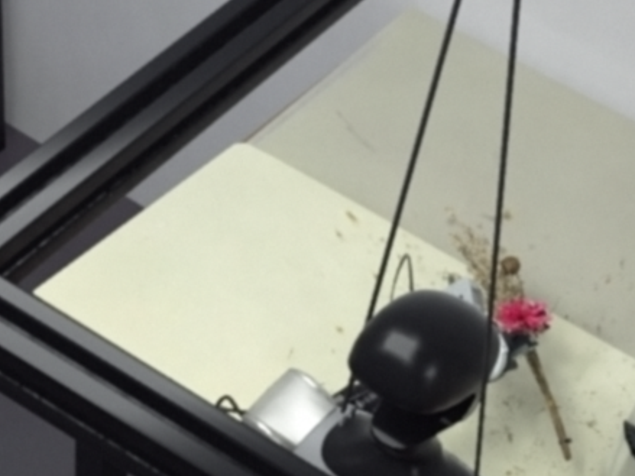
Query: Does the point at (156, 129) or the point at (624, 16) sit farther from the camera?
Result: The point at (624, 16).
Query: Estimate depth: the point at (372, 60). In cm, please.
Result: About 295 centimetres.
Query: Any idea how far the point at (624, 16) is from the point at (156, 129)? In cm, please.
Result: About 173 centimetres.
